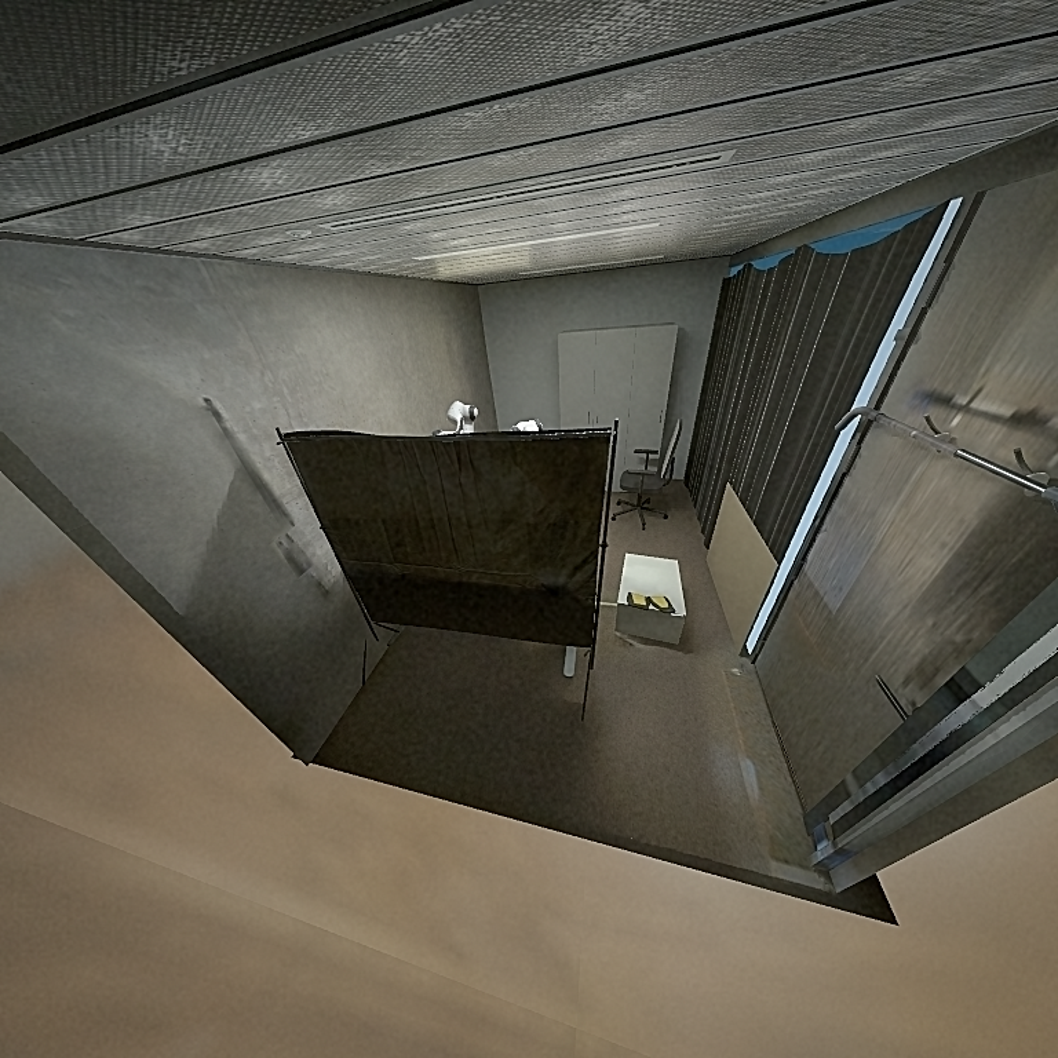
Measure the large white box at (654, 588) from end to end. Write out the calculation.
Actual size ≈ 66.3 cm
Edge pixels: (646, 637), (660, 558)
Size in the image = √((660 - 646)² + (637 - 558)²) = 80 px
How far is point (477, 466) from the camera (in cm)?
147.6
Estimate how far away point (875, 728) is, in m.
1.256
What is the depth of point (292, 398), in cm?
176.7
